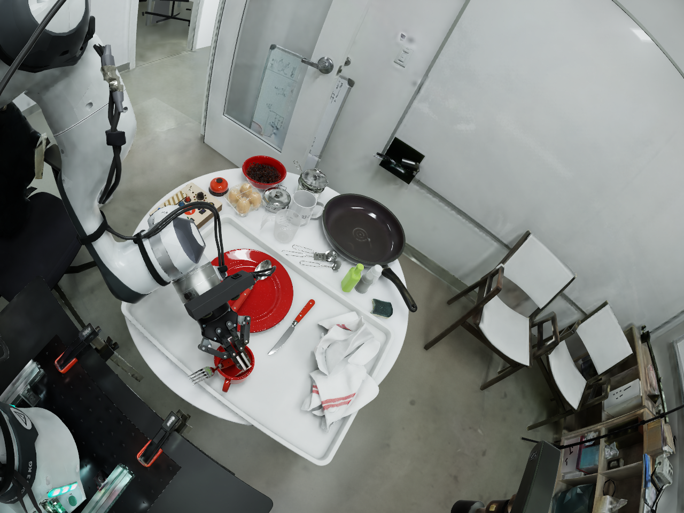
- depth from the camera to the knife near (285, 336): 30.9 inches
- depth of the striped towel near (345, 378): 29.4 inches
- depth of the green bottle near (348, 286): 36.1 inches
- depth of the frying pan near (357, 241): 42.5 inches
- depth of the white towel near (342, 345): 29.0 inches
